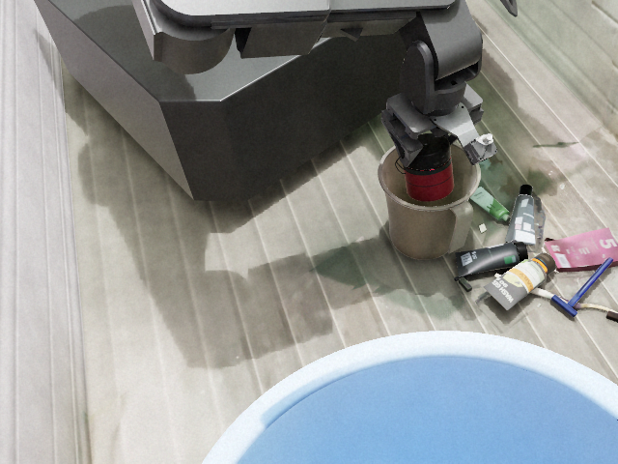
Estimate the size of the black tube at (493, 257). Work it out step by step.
Real size ≈ 9.1 cm
Edges: (456, 265), (518, 253)
Size in the image = √((518 - 456)² + (265 - 253)²) = 63 px
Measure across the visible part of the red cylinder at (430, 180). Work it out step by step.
Real size ≈ 6.5 cm
Edges: (405, 184), (453, 177)
Size in the image = √((453 - 405)² + (184 - 177)²) = 49 px
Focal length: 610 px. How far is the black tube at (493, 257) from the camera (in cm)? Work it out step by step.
Distance = focal length · real size / size in the image = 610 · 9.1 / 63 = 88.1 cm
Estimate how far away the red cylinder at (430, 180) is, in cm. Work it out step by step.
Distance = focal length · real size / size in the image = 610 · 6.5 / 49 = 80.9 cm
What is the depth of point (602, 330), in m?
0.845
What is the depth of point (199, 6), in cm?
54.0
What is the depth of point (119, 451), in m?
0.799
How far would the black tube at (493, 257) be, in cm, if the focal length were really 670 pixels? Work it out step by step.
Distance = focal length · real size / size in the image = 670 · 9.1 / 63 = 96.8 cm
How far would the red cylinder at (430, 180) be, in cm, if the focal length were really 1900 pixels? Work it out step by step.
Distance = focal length · real size / size in the image = 1900 · 6.5 / 49 = 252.0 cm
